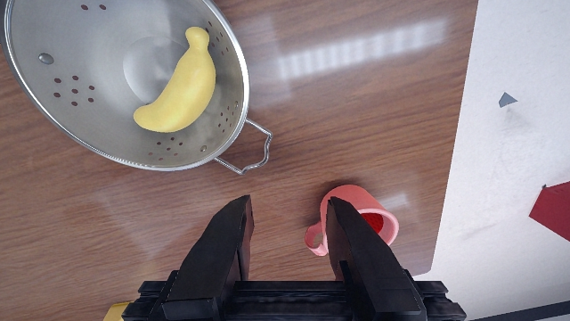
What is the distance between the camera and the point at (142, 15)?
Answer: 98 millimeters
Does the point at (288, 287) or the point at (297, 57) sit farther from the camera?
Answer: the point at (297, 57)
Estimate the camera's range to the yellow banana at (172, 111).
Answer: 106 millimeters
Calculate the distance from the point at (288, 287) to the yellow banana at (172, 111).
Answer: 106 millimeters
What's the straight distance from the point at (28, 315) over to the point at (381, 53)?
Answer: 512 millimeters
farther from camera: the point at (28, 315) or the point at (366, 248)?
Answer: the point at (28, 315)
